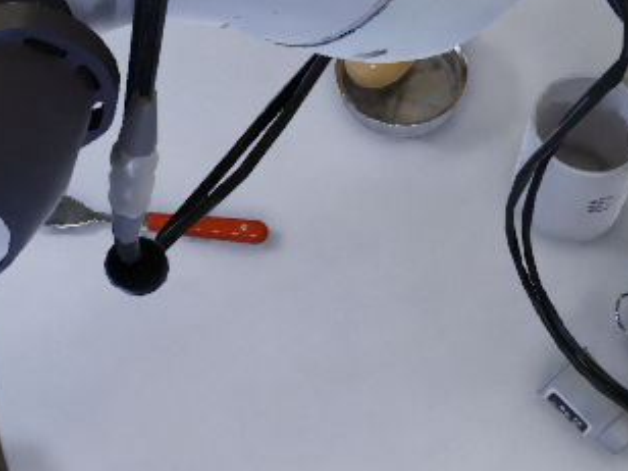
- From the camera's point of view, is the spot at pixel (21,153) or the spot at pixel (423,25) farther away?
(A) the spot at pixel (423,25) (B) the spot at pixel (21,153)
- A
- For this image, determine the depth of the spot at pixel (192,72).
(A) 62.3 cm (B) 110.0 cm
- B
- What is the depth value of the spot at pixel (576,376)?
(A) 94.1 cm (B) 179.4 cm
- A
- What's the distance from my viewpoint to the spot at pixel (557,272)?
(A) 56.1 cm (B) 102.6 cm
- B
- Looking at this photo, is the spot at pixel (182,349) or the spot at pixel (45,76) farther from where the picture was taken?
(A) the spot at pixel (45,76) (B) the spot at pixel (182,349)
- B
